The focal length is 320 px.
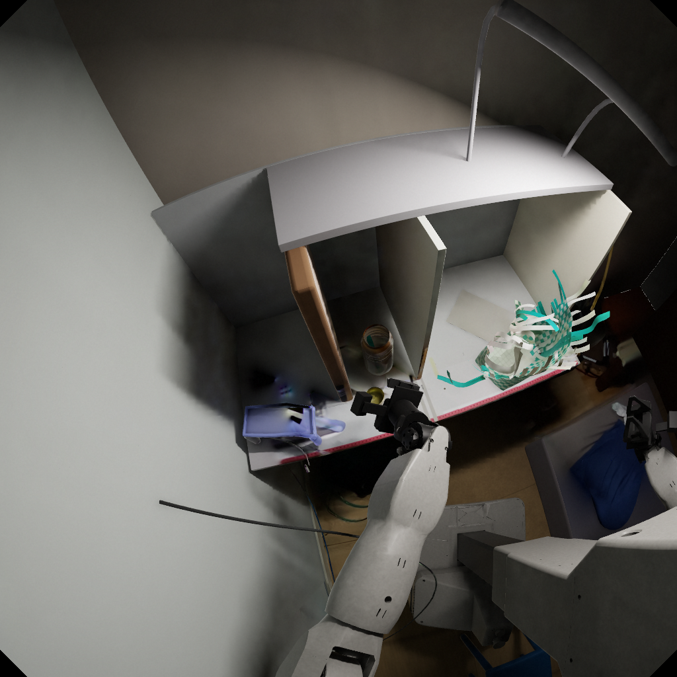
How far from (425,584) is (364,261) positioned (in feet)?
3.83

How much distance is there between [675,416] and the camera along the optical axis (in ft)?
1.28

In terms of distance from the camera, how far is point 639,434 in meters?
0.44

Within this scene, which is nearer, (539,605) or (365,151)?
(539,605)

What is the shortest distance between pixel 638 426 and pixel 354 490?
123.5cm

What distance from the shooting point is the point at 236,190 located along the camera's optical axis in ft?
2.13

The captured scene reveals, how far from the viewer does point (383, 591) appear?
1.007ft

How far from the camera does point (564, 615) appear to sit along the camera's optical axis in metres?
0.24

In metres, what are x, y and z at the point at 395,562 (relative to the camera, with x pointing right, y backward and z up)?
(0.073, -0.335, -0.291)

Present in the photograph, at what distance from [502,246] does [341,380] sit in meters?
0.80

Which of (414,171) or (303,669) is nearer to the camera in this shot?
(303,669)

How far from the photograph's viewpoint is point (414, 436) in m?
0.49

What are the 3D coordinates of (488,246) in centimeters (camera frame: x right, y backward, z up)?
(53.6, -101.5, 33.0)

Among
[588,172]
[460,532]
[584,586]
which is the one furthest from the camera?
[460,532]

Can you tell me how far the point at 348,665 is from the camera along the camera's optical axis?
0.827 feet

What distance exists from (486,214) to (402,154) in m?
0.46

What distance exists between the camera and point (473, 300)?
99.3 centimetres
